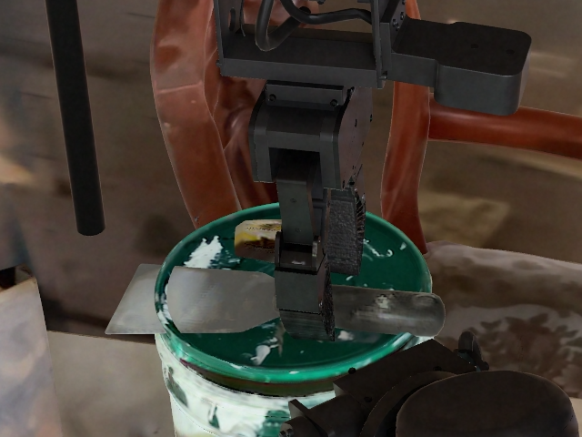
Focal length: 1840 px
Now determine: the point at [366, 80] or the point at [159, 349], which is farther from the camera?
the point at [159, 349]
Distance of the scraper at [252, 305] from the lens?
1185 millimeters
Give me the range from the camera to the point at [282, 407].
1141 millimeters
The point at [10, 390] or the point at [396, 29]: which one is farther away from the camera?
the point at [10, 390]
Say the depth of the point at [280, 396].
1135 millimeters
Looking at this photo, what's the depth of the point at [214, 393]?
1154 millimeters
